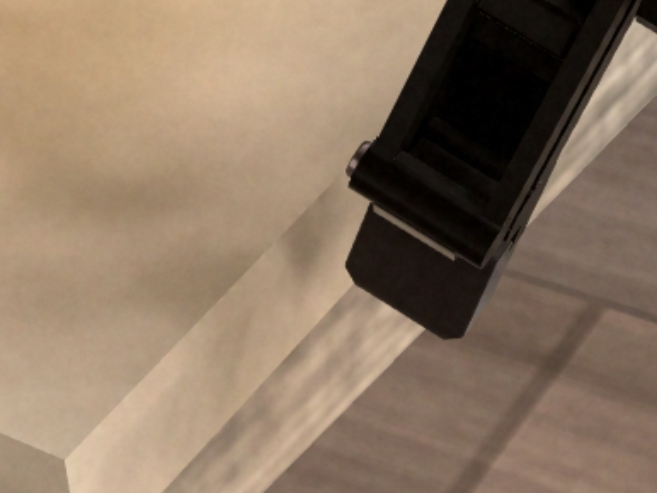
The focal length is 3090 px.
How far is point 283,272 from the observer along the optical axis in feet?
1.322

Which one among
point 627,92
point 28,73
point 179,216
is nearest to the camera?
point 179,216

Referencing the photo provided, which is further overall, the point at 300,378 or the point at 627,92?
the point at 627,92

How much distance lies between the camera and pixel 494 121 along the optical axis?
14.55 inches

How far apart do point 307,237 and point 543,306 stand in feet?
3.646

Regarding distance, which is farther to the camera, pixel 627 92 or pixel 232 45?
pixel 627 92

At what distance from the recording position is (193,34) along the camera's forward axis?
17.18 inches

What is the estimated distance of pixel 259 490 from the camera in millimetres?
429

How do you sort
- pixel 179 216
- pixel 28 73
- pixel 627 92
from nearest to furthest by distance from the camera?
pixel 179 216
pixel 28 73
pixel 627 92

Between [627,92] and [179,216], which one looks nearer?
[179,216]

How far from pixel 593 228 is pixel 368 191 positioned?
1200 millimetres

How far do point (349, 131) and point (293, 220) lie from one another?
2.1 cm

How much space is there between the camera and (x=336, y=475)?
1.424m

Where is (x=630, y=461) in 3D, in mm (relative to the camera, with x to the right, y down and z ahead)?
(139, 99, 1423)

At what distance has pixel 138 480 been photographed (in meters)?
0.384

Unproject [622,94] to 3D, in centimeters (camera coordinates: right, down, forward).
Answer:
(4.7, -2.4, 48.9)

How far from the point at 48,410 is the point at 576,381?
1.104 meters

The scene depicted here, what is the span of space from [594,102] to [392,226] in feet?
0.339

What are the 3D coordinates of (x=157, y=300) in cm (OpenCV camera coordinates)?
(-2.2, 0.7, 39.0)

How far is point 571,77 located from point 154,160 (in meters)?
0.081

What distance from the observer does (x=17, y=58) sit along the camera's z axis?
0.433 meters

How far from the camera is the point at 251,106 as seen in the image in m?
0.422

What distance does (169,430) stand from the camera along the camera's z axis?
1.271 ft
